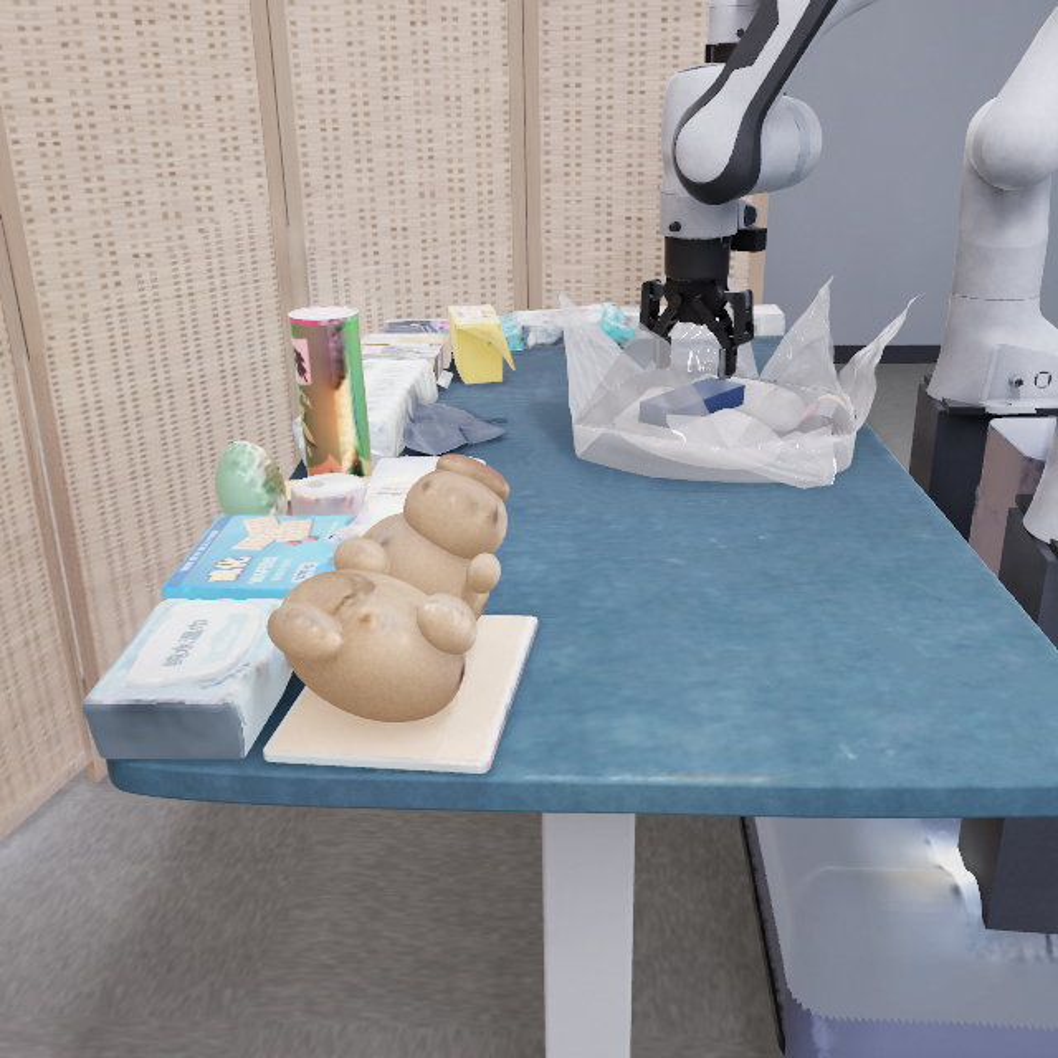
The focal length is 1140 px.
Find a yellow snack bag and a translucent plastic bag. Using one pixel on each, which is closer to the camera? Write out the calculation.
Yellow snack bag: pixel (481, 359), depth ≈ 166.5 cm
Translucent plastic bag: pixel (620, 399), depth ≈ 125.6 cm
Comparison: 125.6 < 166.5
Closer to the camera: translucent plastic bag
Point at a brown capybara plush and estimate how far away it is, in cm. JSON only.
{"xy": [414, 657], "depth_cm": 73.5}
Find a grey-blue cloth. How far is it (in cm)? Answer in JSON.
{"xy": [433, 419], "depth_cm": 145.2}
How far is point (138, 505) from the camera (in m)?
2.054
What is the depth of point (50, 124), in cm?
178.0
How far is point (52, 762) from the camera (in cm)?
200.5
